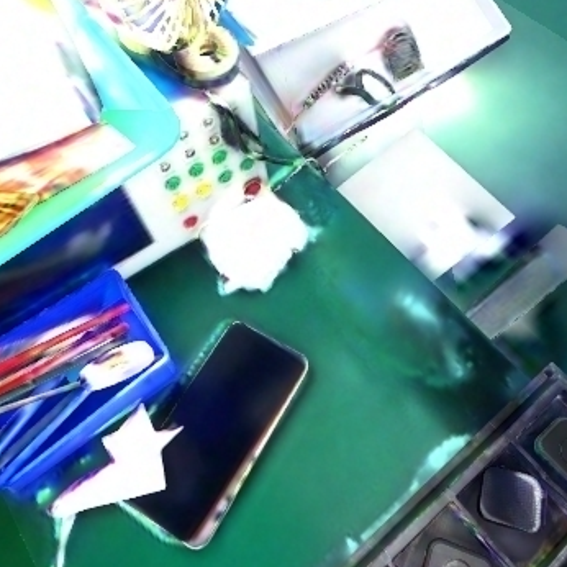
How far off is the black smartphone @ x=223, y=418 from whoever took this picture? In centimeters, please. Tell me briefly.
Estimated at 45.8 centimetres.

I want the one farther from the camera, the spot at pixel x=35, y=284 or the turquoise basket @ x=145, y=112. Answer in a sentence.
The spot at pixel x=35, y=284 is further away.

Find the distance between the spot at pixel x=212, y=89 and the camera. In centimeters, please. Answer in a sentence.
It's about 43.1 centimetres away.

